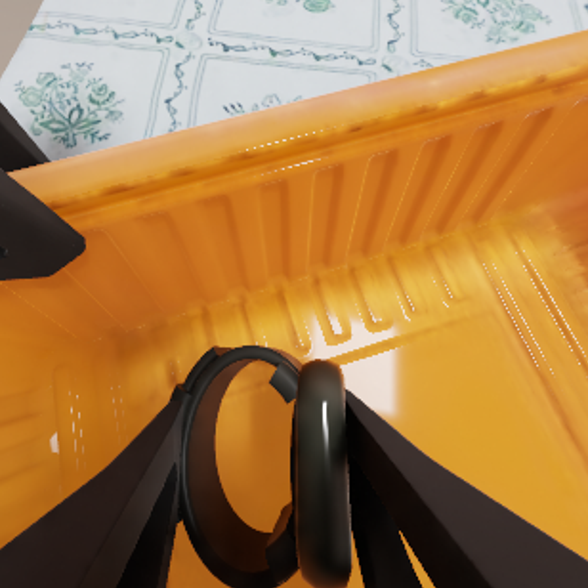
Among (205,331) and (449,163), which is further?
(205,331)

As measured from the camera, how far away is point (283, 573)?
0.088 metres

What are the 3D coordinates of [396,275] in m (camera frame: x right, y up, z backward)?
(0.035, 0.011, -0.142)

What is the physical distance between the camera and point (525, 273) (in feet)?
0.489

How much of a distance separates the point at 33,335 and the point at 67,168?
0.067 m

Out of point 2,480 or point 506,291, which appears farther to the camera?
point 506,291

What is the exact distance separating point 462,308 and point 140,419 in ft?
0.391

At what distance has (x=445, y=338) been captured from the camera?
141 mm

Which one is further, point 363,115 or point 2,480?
point 2,480

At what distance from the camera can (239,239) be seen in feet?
0.335

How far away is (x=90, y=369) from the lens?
0.125 m

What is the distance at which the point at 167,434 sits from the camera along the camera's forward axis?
3.14 inches

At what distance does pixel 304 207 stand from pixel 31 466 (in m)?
0.114

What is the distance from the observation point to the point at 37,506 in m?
0.115

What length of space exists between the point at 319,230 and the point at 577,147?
3.54 inches

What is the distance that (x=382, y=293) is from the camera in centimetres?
14.1

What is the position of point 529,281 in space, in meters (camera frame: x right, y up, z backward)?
(0.085, 0.010, -0.149)

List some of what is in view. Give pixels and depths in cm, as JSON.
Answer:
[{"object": "black smartwatch", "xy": [319, 394], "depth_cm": 8.7}]
